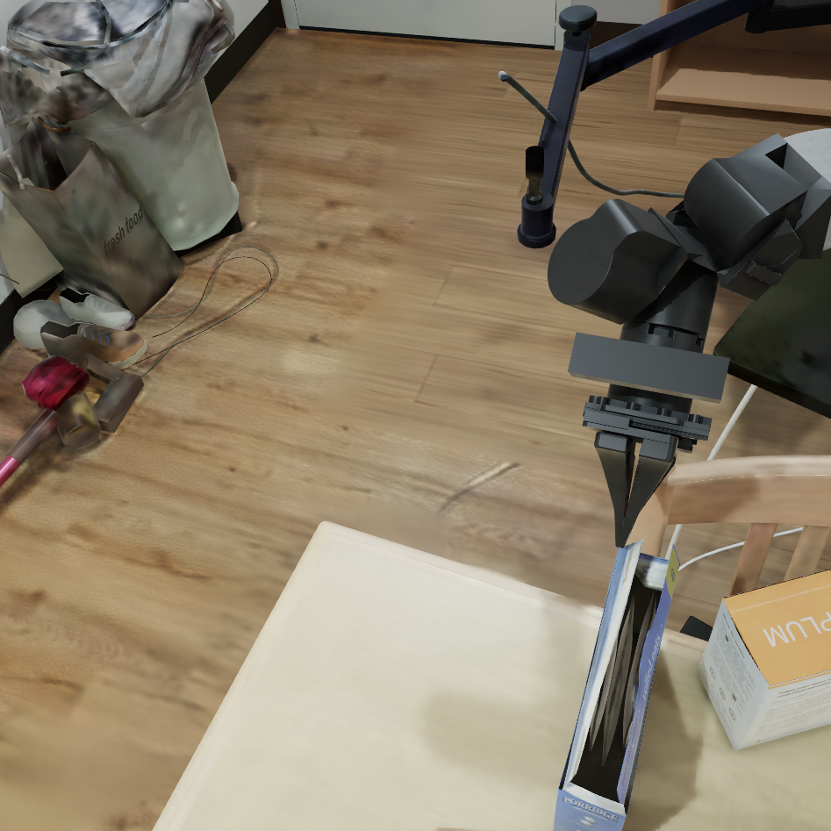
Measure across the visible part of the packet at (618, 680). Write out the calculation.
Real size ≈ 12.7 cm
Edge pixels: (601, 760), (634, 606)
Size in the image = √((634 − 601)² + (760 − 606)²) = 157 px
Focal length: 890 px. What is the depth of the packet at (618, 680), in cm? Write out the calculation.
Depth = focal length × real size ÷ size in the image = 890 × 12.7 ÷ 157 = 72.0 cm
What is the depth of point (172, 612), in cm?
171.5
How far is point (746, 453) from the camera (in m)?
1.79
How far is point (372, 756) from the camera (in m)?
0.75
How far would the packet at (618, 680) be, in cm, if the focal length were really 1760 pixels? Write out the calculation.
Depth = focal length × real size ÷ size in the image = 1760 × 12.7 ÷ 157 = 142.4 cm
